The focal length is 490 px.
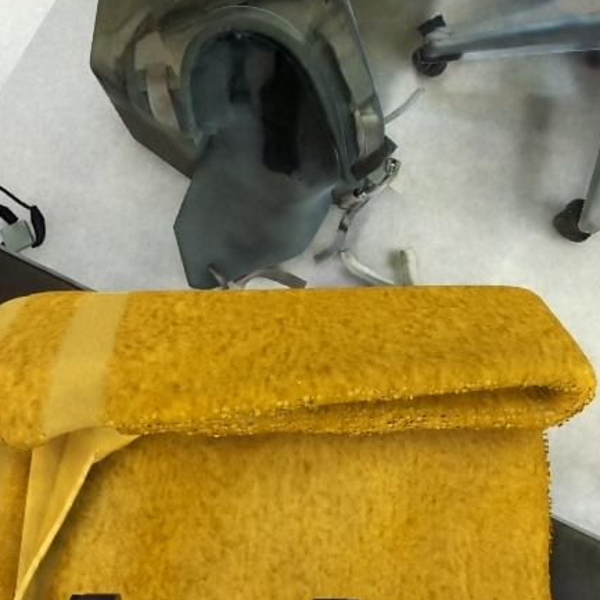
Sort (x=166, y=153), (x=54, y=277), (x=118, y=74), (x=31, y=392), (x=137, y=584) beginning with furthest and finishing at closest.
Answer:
(x=166, y=153) → (x=118, y=74) → (x=54, y=277) → (x=137, y=584) → (x=31, y=392)

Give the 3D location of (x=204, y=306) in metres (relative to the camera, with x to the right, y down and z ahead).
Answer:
(-0.027, 0.002, 0.137)

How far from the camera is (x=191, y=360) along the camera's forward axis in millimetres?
122

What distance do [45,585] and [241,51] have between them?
1.410 feet

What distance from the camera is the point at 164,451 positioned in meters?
0.144

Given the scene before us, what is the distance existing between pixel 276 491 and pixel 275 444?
12 millimetres

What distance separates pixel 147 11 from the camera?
608 mm

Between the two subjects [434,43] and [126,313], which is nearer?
[126,313]

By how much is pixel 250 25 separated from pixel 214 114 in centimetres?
11.1

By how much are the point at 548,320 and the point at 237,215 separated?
591 millimetres

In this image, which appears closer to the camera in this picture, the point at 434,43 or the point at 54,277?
the point at 54,277

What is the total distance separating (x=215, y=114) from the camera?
19.91 inches

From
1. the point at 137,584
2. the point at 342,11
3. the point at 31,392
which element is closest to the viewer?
the point at 31,392

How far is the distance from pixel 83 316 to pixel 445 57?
0.842 meters

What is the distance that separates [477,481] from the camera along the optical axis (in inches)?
5.93

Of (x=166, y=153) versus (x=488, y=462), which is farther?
(x=166, y=153)

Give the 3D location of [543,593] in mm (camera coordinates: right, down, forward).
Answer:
(67, 81, 155)

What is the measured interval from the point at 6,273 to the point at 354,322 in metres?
0.120

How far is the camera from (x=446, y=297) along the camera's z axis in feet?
0.483

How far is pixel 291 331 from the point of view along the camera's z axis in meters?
0.132

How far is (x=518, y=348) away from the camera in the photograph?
0.435 ft

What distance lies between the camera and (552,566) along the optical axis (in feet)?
0.572

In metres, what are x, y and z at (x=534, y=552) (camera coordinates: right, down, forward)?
(0.066, 0.071, 0.156)
